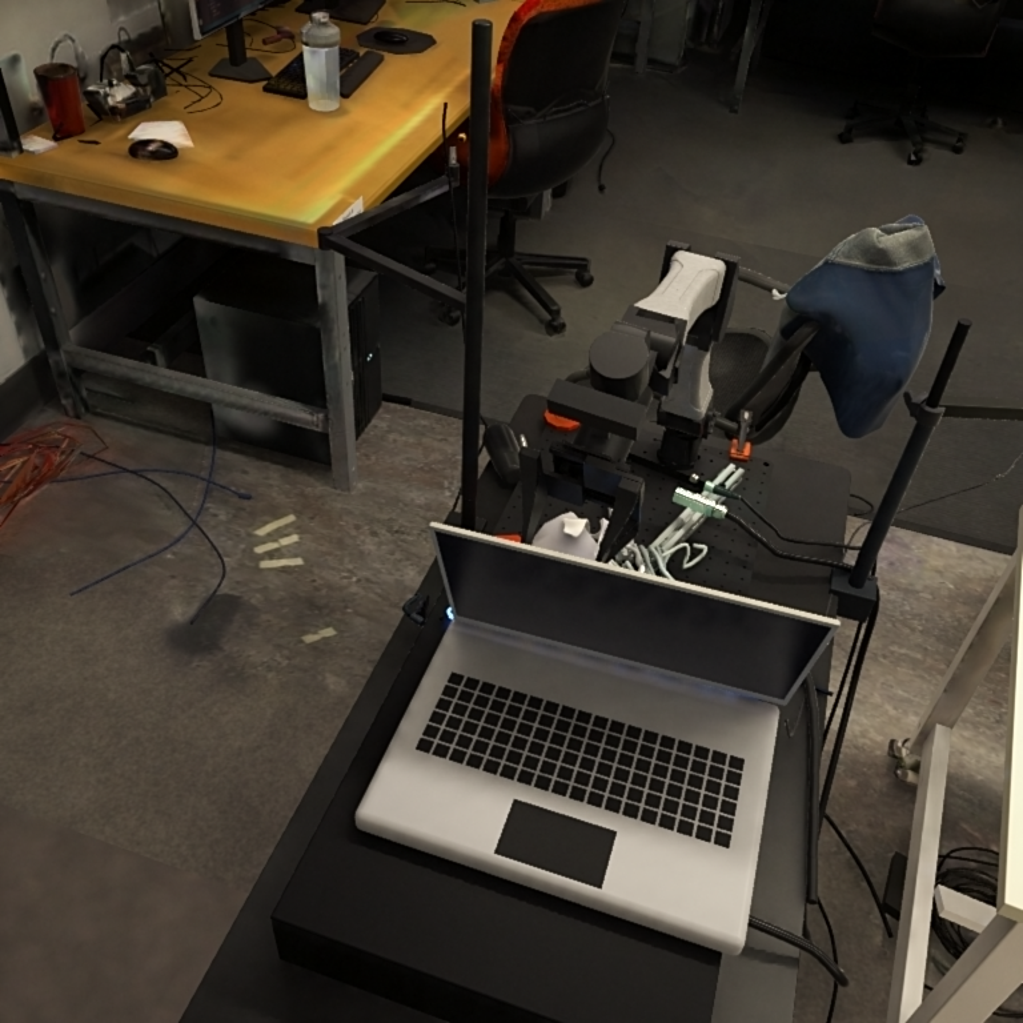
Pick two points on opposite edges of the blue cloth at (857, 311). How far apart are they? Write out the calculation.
Physical size ~ 25.4 cm
Edges: (800, 278), (924, 351)
Size in the image = sqrt((924 - 800)**2 + (351 - 278)**2) = 144 px
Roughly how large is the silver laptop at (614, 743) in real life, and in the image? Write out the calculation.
Physical size ~ 39.5 cm
Edges: (415, 693), (768, 783)
Size in the image = sqrt((768 - 415)**2 + (783 - 693)**2) = 364 px
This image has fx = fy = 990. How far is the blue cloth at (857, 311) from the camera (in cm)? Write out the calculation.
Distance = focal length * physical size / size in the image = 990 * 25.4 / 144 = 174.6 cm
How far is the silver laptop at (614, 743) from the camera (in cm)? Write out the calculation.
Distance = focal length * physical size / size in the image = 990 * 39.5 / 364 = 107.4 cm
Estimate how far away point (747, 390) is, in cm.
183.2
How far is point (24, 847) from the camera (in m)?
1.85
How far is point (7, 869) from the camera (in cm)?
182.0
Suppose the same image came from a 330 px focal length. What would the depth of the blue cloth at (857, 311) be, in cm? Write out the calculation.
Distance = focal length * physical size / size in the image = 330 * 25.4 / 144 = 58.2 cm
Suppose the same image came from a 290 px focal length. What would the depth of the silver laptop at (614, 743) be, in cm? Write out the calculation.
Distance = focal length * physical size / size in the image = 290 * 39.5 / 364 = 31.5 cm
